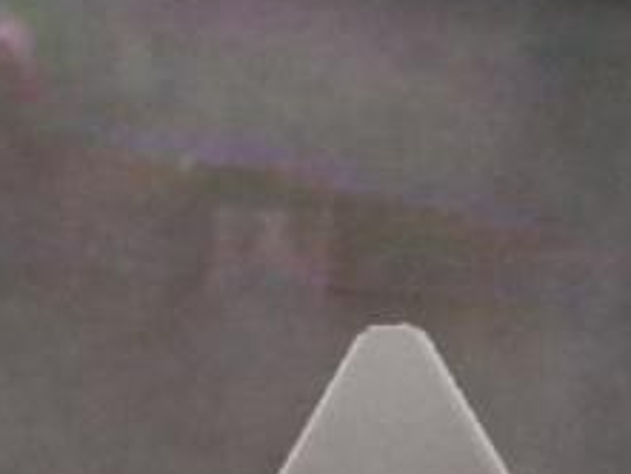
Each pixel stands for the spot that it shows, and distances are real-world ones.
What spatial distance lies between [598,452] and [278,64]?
7.4 cm

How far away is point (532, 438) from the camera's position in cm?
22.5

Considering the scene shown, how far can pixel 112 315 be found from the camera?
0.233 m

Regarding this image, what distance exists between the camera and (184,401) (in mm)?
231

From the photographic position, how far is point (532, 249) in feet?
0.752

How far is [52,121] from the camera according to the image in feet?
0.782

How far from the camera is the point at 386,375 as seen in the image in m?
0.104

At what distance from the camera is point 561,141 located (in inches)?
9.10

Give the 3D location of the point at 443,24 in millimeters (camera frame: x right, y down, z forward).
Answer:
(19, -32, 235)

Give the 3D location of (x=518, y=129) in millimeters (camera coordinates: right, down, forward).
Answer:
(30, -16, 232)

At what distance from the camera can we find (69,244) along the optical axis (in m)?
0.235

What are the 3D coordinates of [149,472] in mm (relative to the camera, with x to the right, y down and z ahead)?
(-24, 34, 230)

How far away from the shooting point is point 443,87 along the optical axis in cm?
23.4
